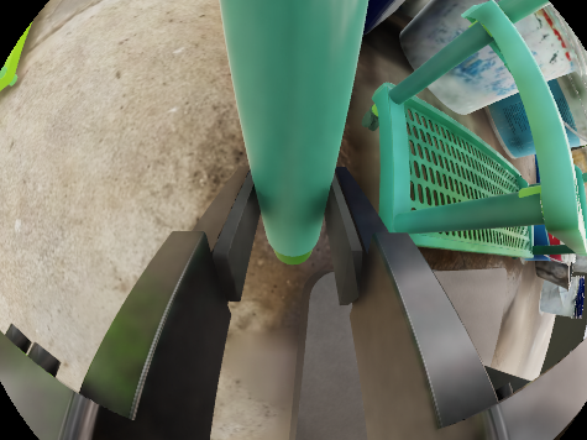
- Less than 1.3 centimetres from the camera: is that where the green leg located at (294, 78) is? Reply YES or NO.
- NO
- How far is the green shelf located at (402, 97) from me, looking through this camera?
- 23.1 centimetres
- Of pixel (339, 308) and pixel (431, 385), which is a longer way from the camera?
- Pixel (339, 308)
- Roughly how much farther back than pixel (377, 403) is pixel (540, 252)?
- 30.9 centimetres
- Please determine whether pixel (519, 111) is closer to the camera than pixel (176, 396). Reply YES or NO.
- NO
